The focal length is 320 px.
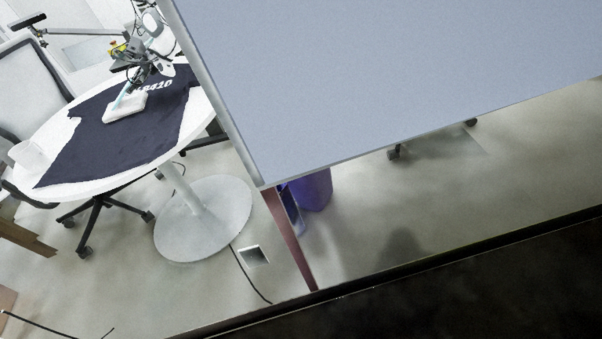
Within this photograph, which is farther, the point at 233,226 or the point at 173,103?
the point at 233,226

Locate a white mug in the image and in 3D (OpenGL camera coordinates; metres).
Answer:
(28,160), at (-0.966, 0.032, -1.143)

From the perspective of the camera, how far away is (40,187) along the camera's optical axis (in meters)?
1.096

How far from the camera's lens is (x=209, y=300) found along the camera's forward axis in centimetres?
148.3

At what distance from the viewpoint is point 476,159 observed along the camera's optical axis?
164.8 cm

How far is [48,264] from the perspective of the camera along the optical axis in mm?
1907

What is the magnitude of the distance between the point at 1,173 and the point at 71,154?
1.059 m

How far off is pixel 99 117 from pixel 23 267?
1299 millimetres

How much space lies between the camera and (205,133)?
2.461 meters

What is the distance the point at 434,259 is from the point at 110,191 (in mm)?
1880

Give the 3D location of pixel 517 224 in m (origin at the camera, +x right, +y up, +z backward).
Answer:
(0.916, -0.234, -1.362)

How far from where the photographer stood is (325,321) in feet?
4.230

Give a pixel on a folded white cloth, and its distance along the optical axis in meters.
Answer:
(131,101), 1.323 meters

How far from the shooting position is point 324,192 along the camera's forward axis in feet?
5.370

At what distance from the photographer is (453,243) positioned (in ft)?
4.515

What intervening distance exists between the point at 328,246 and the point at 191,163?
120.9cm

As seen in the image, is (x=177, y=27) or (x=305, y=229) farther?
(x=305, y=229)

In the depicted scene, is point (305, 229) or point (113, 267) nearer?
point (305, 229)

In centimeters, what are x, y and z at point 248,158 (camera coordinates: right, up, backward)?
(-12.6, 2.6, -78.0)
